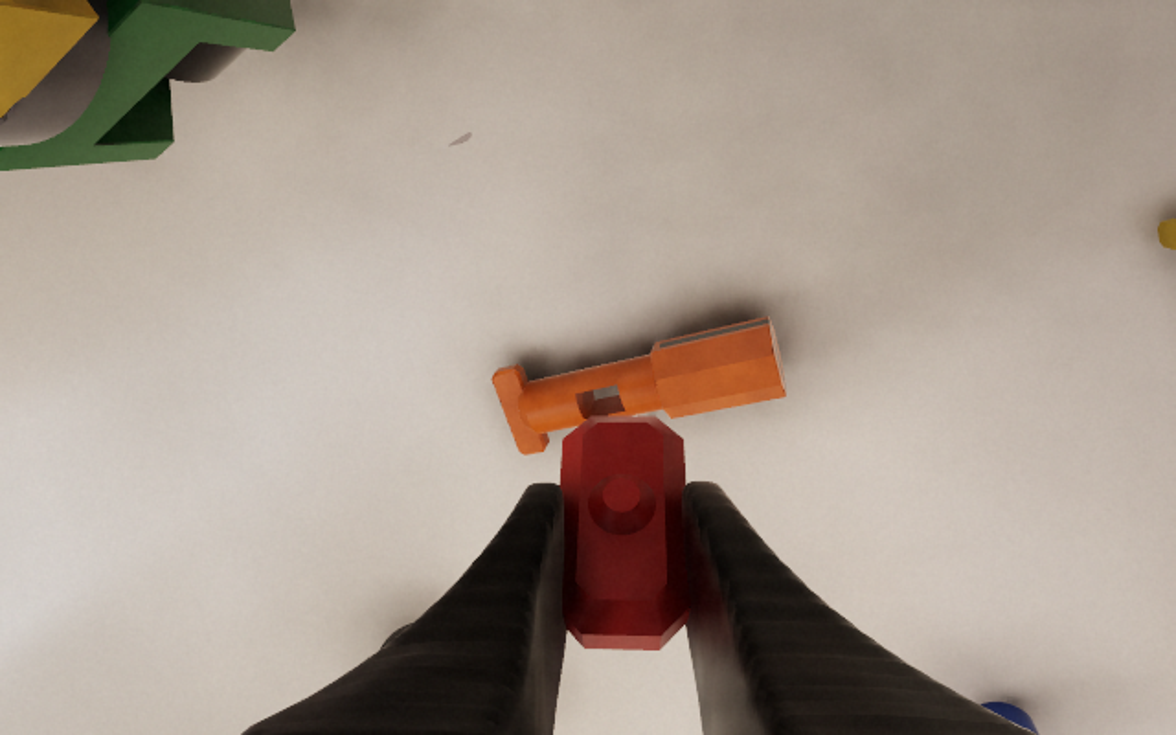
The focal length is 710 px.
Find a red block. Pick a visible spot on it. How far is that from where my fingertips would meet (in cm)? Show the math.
Where the fingertips would meet: at (622, 527), depth ≈ 12.3 cm
Red block: at (621, 596), depth ≈ 10.8 cm
Forward = object depth − fingertip depth = 10.8 − 12.3 = -1.5 cm
Right of the fingertips ≈ -0.1 cm
Down from the fingertips ≈ 0.7 cm
Distance = √(forward² + right² + down²) = √((-1.5)² + (-0.1)² + 0.7²) = 1.7 cm
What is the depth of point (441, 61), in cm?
17.8
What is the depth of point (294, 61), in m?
0.185
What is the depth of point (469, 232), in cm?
19.3
